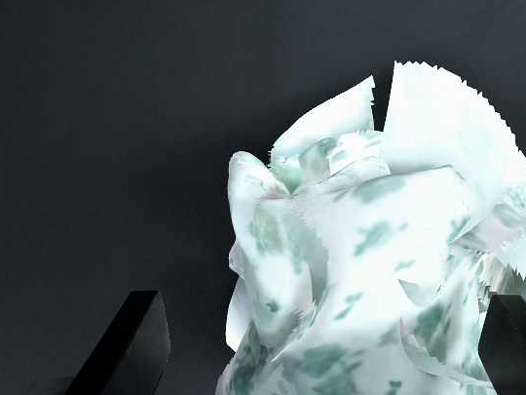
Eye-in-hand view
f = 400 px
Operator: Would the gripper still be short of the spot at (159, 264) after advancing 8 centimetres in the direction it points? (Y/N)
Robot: N
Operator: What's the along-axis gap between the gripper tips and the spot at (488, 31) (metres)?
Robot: 0.030
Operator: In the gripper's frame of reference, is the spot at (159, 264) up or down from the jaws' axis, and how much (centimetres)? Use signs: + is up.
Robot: -2.7
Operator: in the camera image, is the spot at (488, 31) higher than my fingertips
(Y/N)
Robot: Y
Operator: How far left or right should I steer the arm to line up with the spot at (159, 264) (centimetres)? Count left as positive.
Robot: 7.2
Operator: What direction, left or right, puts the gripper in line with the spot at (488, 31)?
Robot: right
